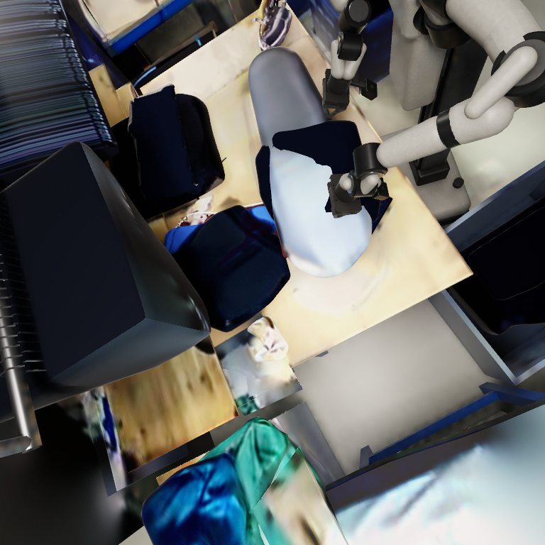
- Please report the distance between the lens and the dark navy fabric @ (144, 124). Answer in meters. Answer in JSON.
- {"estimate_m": 1.33}
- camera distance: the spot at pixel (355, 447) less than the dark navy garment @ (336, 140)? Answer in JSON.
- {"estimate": false}
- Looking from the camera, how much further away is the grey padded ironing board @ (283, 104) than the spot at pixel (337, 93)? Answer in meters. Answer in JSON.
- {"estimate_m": 0.19}
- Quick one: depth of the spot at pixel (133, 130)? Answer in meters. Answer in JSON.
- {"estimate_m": 1.34}
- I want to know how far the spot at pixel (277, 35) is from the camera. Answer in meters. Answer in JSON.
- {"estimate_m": 1.32}
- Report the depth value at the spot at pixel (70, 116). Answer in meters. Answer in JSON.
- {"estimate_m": 0.78}
